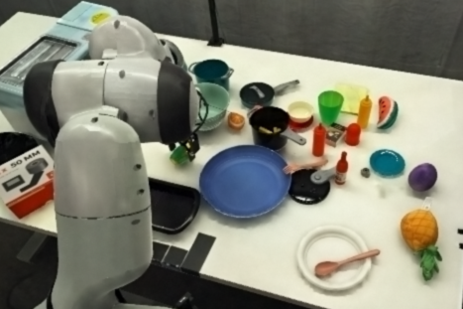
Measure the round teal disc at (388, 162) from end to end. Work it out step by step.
Actual size ≈ 9.6 cm
Endpoints: (370, 162), (404, 162)
Size in pixels = 404 - 370 = 34 px
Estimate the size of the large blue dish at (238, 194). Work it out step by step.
Actual size ≈ 25.2 cm
Endpoints: (199, 181), (291, 181)
Size in pixels = 291 - 199 = 92 px
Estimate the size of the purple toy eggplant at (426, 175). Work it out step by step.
Actual size ≈ 7.8 cm
Endpoints: (409, 184), (436, 170)
Size in pixels = √((436 - 409)² + (184 - 170)²) = 30 px
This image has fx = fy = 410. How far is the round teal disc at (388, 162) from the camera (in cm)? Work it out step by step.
Depth = focal length · actual size / size in pixels = 410 · 9.6 / 34 = 115.8 cm
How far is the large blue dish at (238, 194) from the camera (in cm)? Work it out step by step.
Depth = focal length · actual size / size in pixels = 410 · 25.2 / 92 = 112.3 cm
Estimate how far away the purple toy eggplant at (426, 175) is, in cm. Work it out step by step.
Depth = focal length · actual size / size in pixels = 410 · 7.8 / 30 = 106.6 cm
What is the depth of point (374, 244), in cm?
103.2
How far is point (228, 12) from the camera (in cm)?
168.2
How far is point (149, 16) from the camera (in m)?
1.821
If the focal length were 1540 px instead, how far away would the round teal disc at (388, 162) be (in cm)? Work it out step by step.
Depth = focal length · actual size / size in pixels = 1540 · 9.6 / 34 = 434.8 cm
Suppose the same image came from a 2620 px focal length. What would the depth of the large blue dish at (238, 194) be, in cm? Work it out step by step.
Depth = focal length · actual size / size in pixels = 2620 · 25.2 / 92 = 717.7 cm
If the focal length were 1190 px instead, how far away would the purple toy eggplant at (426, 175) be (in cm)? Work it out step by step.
Depth = focal length · actual size / size in pixels = 1190 · 7.8 / 30 = 309.4 cm
